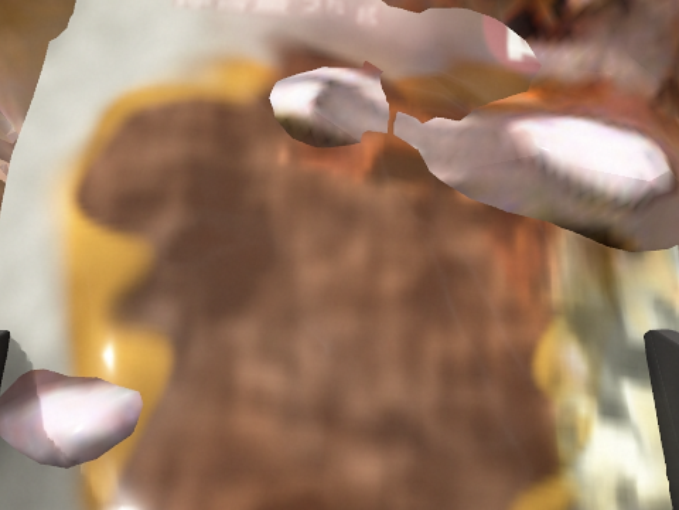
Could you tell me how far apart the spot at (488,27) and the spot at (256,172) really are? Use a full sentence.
The estimated distance from the spot at (256,172) to the spot at (488,27) is 3.7 centimeters.
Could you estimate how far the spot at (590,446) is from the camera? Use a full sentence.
The spot at (590,446) sits 7.8 centimeters from the camera.
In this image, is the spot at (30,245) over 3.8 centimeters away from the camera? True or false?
True.
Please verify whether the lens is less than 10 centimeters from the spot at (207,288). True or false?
True.
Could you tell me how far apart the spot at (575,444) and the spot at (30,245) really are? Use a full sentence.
Measured in 3D, the distance from the spot at (575,444) to the spot at (30,245) is 6.0 centimeters.
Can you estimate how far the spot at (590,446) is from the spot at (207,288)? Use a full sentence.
A straight line from the spot at (207,288) to the spot at (590,446) would be 4.2 centimeters long.
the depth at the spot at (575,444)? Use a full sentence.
The camera depth at the spot at (575,444) is 7.7 centimeters.
